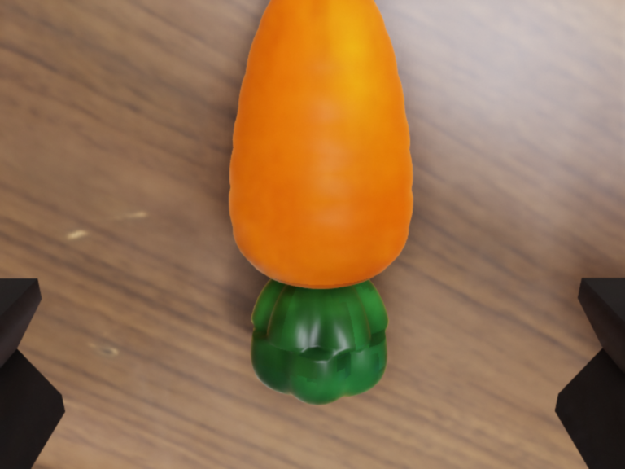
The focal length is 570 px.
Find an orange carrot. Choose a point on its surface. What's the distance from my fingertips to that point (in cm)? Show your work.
Where the fingertips would meet: at (310, 318), depth ≈ 7.9 cm
Orange carrot: at (316, 322), depth ≈ 12.2 cm
Ahead = object depth − fingertip depth = 12.2 − 7.9 = 4.3 cm
Right of the fingertips ≈ 0.1 cm
Down from the fingertips ≈ 0.7 cm
Distance = √(ahead² + right² + down²) = √(4.3² + 0.1² + 0.7²) = 4.4 cm
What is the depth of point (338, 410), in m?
0.167
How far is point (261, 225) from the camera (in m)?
0.110
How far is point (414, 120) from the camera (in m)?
0.139
